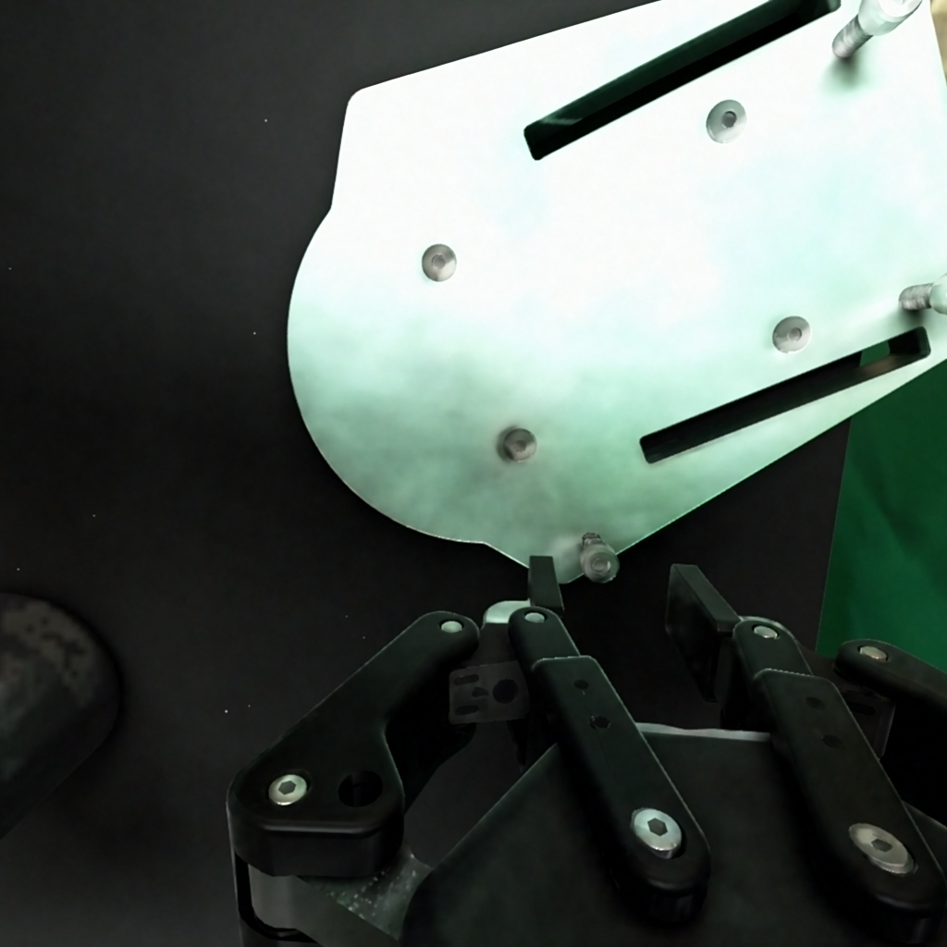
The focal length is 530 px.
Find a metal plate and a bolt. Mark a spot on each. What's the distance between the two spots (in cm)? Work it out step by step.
Metal plate: pixel (630, 261), depth ≈ 17.8 cm
Bolt: pixel (606, 560), depth ≈ 18.3 cm
Offset across the image ≈ 10.2 cm
Depth offset = 18.3 - 17.8 = 0.5 cm
Distance = sqrt(offset across the image^2 + depth offset^2) = sqrt(10.2^2 + 0.5^2) = 10.2 cm
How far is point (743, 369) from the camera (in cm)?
18.4
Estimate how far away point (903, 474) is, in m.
0.352
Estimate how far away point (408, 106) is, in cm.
17.3
